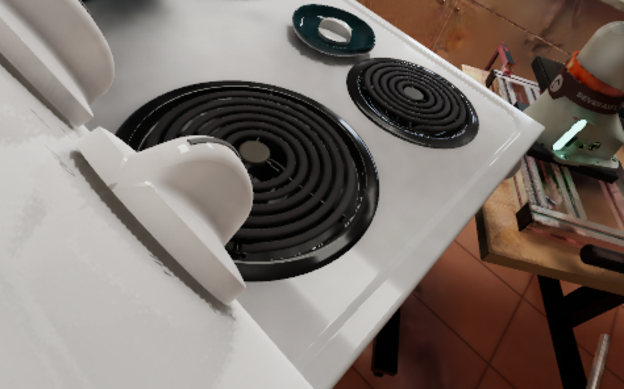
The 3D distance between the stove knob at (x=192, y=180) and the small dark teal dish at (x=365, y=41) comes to 53.2 centimeters.
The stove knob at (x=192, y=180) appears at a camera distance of 7.7 centimeters.
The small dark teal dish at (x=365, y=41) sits 54.2 centimeters from the camera.
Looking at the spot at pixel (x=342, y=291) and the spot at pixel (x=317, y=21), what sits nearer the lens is the spot at pixel (x=342, y=291).
